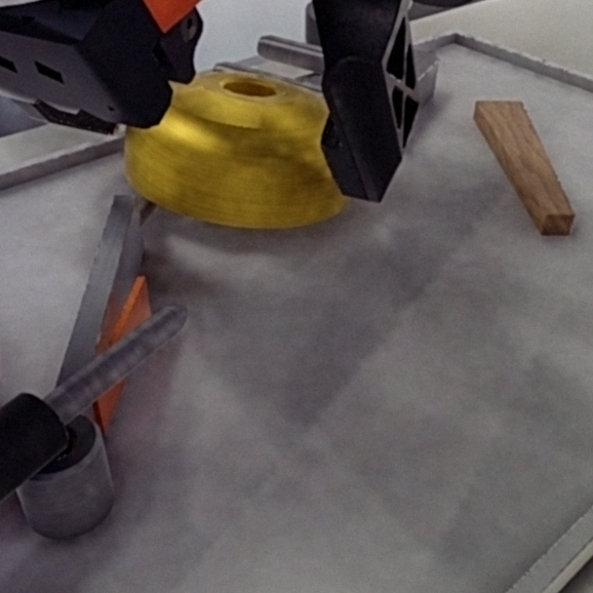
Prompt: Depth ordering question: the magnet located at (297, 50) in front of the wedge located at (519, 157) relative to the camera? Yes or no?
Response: No

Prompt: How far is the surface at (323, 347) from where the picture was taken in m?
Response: 0.178 meters

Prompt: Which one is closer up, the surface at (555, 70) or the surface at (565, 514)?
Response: The surface at (565, 514)

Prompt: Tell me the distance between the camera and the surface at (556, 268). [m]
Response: 0.204 meters

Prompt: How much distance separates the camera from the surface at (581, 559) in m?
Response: 0.132 meters

